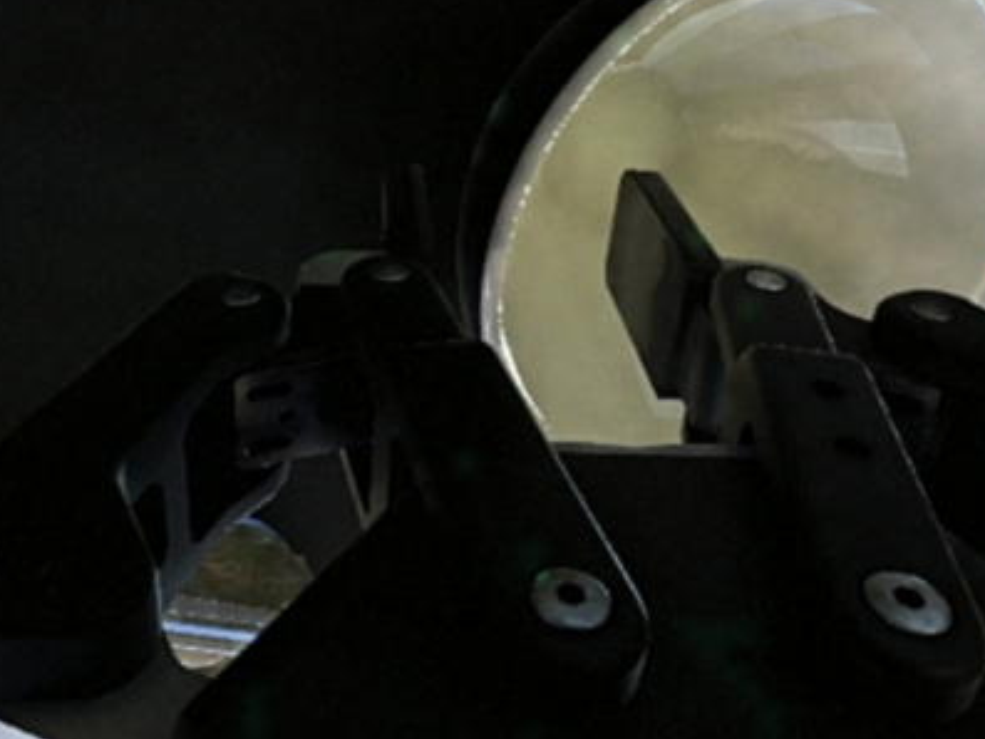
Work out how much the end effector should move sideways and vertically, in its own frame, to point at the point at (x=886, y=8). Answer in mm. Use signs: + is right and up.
+73, +28
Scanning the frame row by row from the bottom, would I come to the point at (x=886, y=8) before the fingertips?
no
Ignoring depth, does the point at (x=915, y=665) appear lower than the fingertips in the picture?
yes
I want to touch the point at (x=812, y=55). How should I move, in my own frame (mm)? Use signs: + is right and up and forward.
+68, +15, +46
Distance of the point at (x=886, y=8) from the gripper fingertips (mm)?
85
